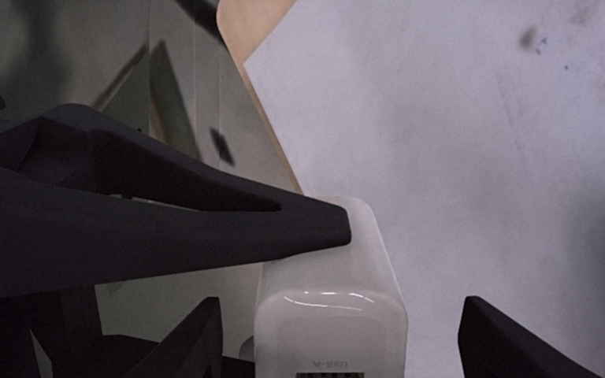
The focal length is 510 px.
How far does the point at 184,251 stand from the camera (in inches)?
3.62

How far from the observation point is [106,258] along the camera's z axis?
0.087 meters

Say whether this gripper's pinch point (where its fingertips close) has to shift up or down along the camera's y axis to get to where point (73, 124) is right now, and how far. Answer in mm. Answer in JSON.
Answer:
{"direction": "up", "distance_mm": 44}

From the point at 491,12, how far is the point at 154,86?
1319 mm

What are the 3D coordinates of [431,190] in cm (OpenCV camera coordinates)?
(6.4, 0.1, 25.4)

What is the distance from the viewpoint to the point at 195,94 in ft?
4.393

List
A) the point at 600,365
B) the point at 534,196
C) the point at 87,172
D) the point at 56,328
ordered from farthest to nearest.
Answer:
the point at 534,196
the point at 600,365
the point at 56,328
the point at 87,172

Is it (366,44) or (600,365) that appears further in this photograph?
(366,44)

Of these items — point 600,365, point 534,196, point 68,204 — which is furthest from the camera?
point 534,196

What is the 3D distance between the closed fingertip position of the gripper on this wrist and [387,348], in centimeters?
2.8

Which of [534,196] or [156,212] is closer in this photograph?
[156,212]

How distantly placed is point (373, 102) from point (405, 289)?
101 mm

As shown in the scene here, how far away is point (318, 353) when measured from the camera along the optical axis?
0.299ft

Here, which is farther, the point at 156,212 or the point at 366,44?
the point at 366,44

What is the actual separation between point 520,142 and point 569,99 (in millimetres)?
26

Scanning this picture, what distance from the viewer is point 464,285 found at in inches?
9.38

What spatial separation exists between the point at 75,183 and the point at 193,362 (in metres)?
0.048

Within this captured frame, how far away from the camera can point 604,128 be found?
208mm

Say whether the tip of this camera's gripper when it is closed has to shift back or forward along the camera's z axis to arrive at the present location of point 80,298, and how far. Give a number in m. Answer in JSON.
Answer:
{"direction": "forward", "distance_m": 0.027}

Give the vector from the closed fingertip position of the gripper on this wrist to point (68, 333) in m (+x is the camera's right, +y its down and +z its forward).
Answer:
(-0.072, 0.009, 0.019)

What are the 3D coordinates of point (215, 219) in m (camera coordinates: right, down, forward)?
(-0.017, 0.006, 0.098)

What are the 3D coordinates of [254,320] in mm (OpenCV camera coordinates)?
(-8, 23, 91)

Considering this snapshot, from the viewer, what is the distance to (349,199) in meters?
0.130

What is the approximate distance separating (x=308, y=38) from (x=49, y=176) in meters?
0.234

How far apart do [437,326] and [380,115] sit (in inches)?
4.43

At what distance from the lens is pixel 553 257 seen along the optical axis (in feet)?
0.707

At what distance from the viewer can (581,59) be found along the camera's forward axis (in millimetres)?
216
